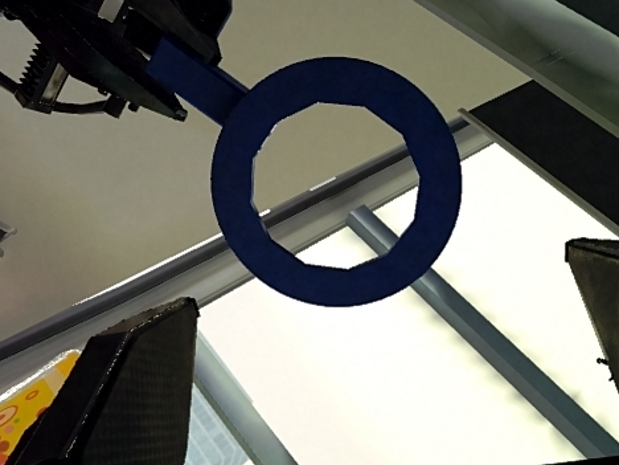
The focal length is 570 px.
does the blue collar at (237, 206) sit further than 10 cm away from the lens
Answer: yes
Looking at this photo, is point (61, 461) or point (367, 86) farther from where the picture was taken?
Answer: point (367, 86)
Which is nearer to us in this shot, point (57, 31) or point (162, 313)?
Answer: point (162, 313)
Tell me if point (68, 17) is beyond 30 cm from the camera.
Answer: no
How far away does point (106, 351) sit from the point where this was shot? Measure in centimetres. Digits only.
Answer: 8.5
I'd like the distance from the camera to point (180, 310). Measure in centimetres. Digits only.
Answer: 10.9
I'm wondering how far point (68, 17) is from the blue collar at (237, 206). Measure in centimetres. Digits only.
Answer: 8.0
